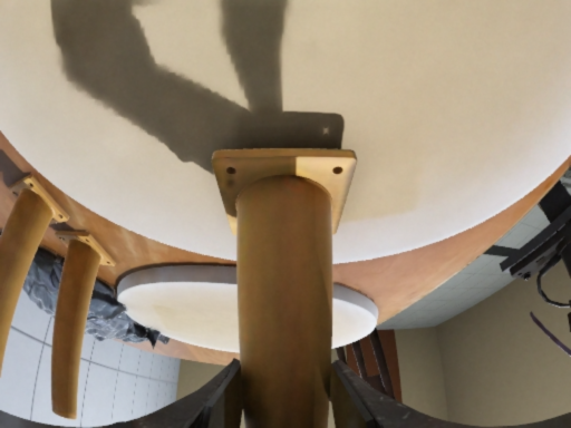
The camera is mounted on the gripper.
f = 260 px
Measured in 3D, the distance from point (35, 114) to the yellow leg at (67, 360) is twenty centimetres.
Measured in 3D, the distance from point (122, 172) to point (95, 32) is eight centimetres.
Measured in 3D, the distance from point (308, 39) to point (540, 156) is seventeen centimetres.
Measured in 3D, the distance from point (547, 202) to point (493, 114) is twenty-four centimetres.
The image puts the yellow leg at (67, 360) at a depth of fourteen centimetres.
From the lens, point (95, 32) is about seven centimetres away.
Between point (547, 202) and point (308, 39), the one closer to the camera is point (308, 39).
